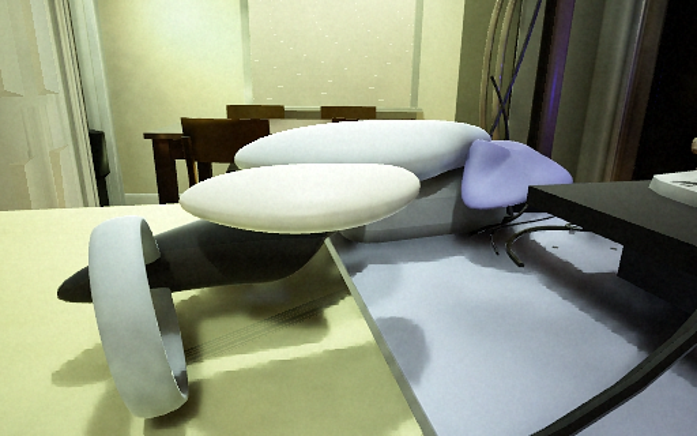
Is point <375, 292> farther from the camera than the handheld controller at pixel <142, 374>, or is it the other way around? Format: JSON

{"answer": "point <375, 292>"}

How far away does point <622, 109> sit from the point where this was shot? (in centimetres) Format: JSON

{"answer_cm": 79.2}

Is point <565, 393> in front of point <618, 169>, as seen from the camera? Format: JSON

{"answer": true}

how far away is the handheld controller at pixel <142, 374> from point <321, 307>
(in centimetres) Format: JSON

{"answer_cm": 13.6}

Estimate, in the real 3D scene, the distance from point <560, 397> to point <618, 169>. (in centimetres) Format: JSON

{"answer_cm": 78.5}

